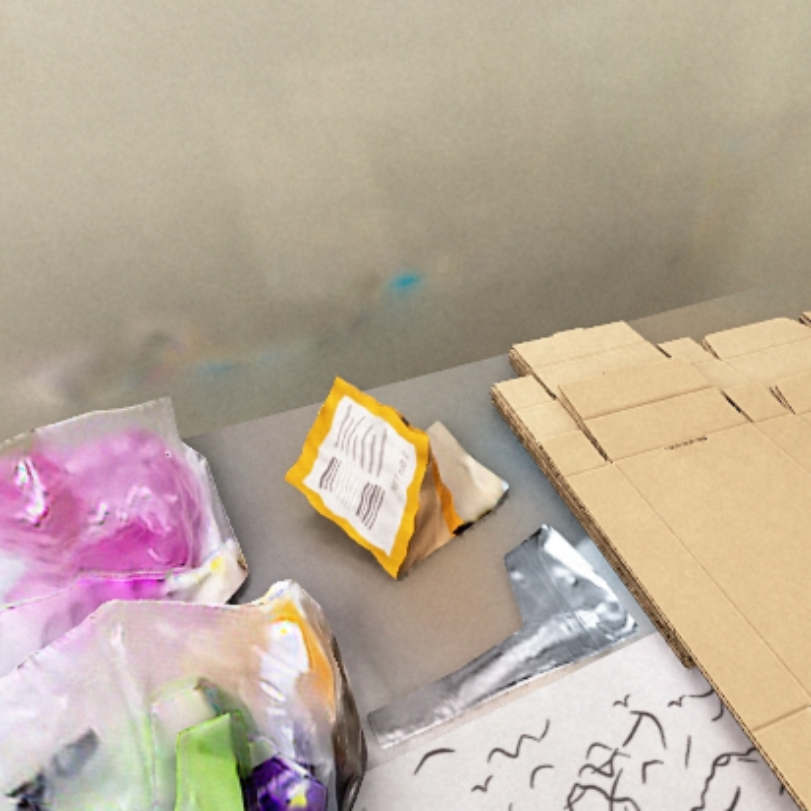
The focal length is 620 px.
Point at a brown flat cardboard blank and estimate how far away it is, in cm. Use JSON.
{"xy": [780, 513], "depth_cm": 39.8}
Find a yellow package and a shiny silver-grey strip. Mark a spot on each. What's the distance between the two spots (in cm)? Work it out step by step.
Yellow package: pixel (389, 478), depth ≈ 40.4 cm
Shiny silver-grey strip: pixel (562, 594), depth ≈ 38.2 cm
Difference in the image plane ≈ 12.8 cm
Depth difference = 40.4 - 38.2 = 2.2 cm
Total distance = √(difference in the image plane² + depth difference²) = √(12.8² + 2.2²) = 13.0 cm
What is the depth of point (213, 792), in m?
0.244
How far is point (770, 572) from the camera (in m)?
0.362
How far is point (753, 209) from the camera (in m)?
1.096
